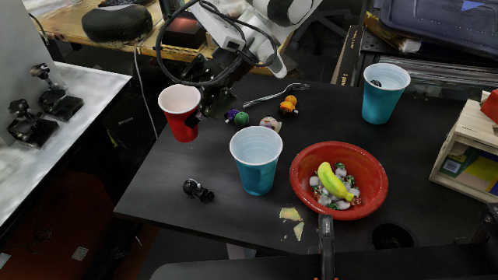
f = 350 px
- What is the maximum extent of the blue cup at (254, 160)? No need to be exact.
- 13 centimetres
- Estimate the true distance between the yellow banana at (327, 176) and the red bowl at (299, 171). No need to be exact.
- 5 centimetres
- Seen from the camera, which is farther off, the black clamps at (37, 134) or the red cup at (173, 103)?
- The black clamps
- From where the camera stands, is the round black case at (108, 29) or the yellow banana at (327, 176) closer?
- The yellow banana
